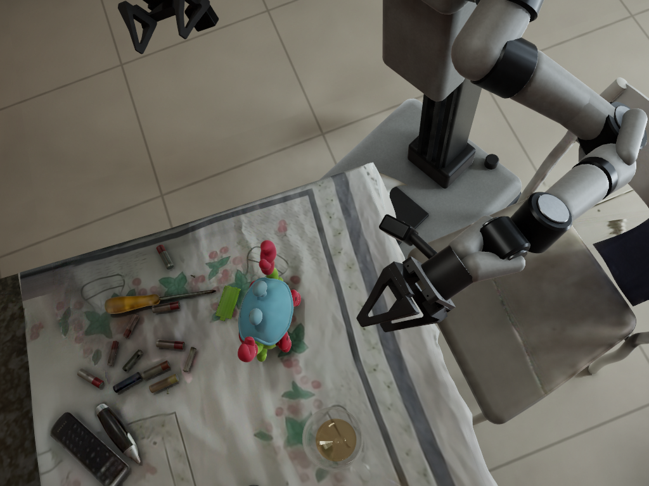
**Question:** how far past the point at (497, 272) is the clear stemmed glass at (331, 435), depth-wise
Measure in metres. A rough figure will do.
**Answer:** 0.14 m.

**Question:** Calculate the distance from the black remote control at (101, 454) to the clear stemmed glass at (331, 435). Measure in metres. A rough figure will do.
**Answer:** 0.40 m.

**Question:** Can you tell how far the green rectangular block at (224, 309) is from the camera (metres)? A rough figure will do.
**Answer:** 1.06 m.

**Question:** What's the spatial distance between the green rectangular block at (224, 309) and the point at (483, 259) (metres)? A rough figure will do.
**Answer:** 0.51 m.

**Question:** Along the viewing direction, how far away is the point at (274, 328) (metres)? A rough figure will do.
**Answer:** 0.95 m.

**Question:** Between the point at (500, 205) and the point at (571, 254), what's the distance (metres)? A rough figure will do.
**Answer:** 0.38 m.

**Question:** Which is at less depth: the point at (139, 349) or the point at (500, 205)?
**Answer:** The point at (139, 349).

